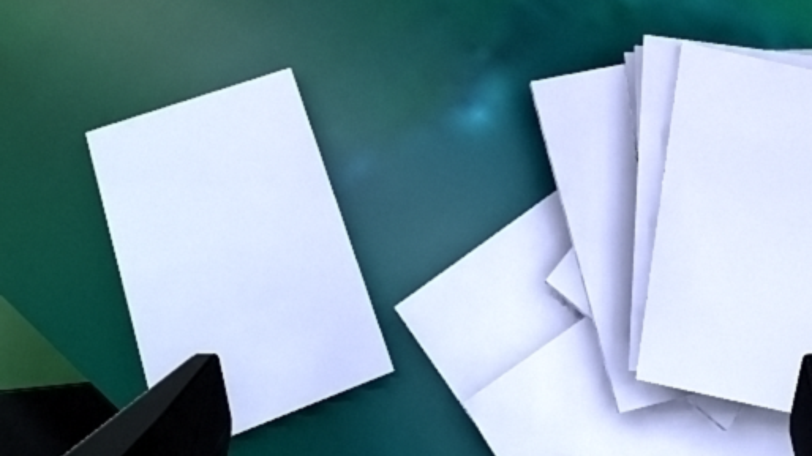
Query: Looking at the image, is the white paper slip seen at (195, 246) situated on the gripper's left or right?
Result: Left
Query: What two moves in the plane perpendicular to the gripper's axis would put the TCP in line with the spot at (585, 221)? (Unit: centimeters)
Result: 1.9 centimeters right; 3.7 centimeters down
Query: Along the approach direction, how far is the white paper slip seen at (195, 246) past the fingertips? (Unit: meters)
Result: ~0.086 meters
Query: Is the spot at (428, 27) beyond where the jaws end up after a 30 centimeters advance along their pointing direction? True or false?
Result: False
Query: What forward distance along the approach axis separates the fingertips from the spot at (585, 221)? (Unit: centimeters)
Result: ~9.0 centimeters
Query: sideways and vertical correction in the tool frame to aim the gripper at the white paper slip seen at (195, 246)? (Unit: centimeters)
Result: 7.7 centimeters left; 4.2 centimeters down
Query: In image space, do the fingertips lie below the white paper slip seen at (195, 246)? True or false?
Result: True
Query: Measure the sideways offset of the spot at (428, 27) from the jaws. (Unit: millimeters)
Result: 22 millimeters left
